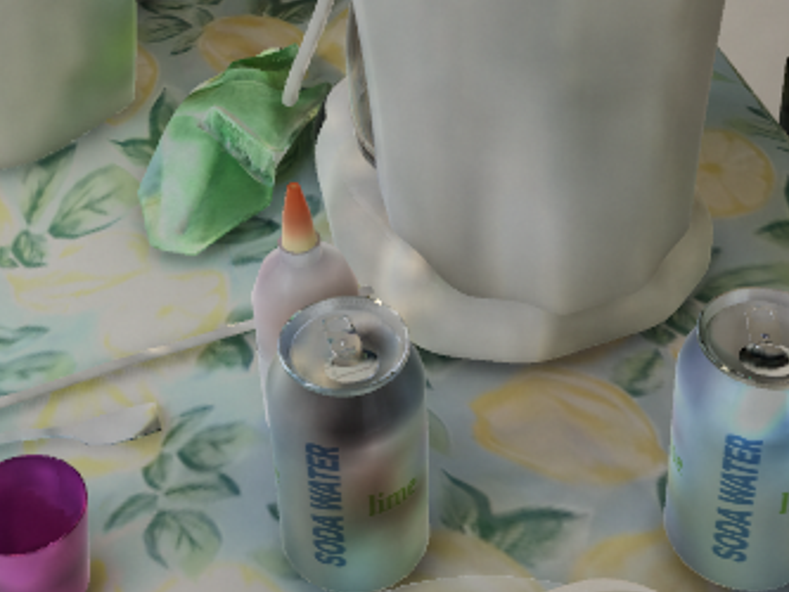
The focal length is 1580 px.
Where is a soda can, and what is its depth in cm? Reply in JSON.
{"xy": [745, 375], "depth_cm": 60.4}
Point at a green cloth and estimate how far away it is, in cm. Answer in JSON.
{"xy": [188, 188], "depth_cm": 88.4}
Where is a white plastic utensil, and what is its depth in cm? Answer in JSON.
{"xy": [126, 422], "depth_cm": 75.9}
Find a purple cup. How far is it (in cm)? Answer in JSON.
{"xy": [24, 564], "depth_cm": 63.9}
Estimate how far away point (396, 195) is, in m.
0.773
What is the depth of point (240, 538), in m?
0.702
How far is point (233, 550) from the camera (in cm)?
69.7
